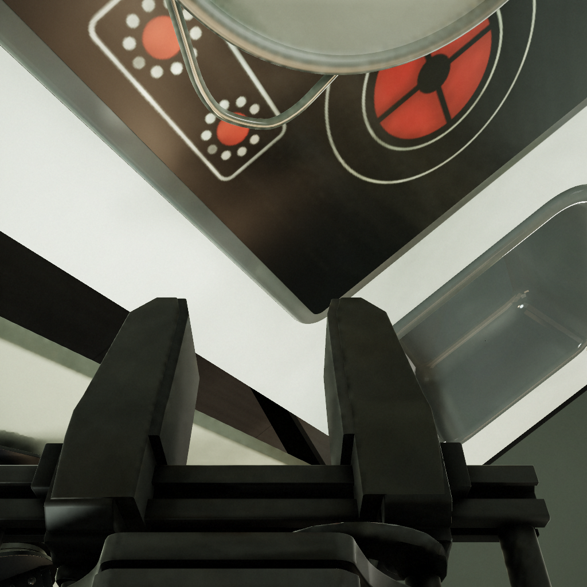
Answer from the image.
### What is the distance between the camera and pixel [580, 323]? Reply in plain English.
48.8cm or so.

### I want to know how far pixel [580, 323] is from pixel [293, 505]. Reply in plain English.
The distance is about 46.1cm.

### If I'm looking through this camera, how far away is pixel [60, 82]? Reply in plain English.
Somewhere near 14.9cm.

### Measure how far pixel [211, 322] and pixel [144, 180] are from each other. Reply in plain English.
About 7.9cm, straight-line.

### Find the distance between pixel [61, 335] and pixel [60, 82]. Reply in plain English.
They're about 87.5cm apart.

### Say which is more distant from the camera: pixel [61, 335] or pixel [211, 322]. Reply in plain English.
The farther one is pixel [61, 335].

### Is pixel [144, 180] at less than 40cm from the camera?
yes

